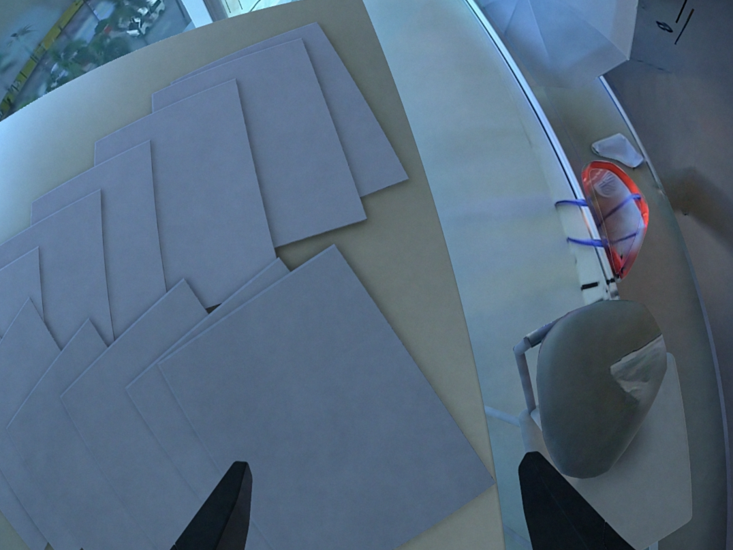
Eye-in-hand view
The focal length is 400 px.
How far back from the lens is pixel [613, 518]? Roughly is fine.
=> around 56 cm
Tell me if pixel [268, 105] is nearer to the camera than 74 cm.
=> yes
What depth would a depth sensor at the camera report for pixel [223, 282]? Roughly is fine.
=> around 38 cm
